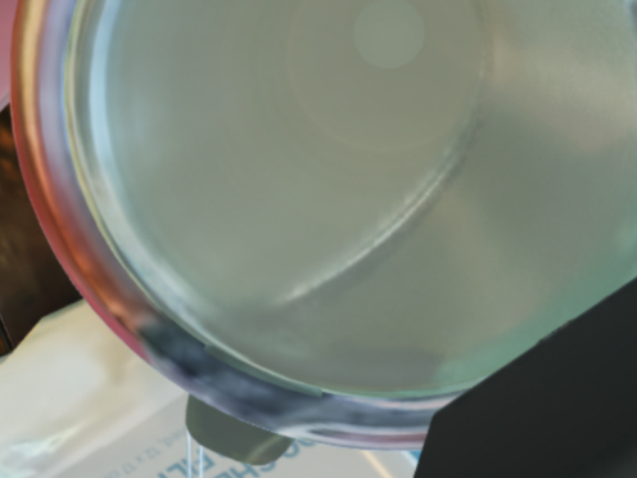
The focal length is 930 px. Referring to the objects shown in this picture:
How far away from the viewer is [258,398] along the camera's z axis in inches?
6.73

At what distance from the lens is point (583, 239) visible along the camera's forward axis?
162mm

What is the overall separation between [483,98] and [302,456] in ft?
0.374

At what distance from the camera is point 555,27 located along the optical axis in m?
0.164

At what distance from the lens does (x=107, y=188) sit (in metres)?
0.160

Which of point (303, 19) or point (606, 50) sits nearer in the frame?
point (606, 50)

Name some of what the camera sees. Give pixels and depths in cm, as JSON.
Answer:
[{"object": "red coffee dripper", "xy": [50, 8], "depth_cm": 14.4}]

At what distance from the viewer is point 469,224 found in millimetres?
183

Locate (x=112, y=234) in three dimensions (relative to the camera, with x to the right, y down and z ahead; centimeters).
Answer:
(-3.6, -0.1, 16.2)

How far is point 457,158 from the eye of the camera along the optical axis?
193 millimetres

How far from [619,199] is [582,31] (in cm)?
2.9

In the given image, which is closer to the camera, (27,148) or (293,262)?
(27,148)

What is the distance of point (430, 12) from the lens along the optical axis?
20.6 centimetres

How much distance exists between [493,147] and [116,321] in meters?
0.081

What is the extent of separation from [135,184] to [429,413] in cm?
6.7

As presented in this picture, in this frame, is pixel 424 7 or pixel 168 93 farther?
pixel 424 7

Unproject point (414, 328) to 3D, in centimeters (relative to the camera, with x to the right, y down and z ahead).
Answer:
(1.8, 1.7, 17.5)

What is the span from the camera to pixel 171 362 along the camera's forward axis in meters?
0.169
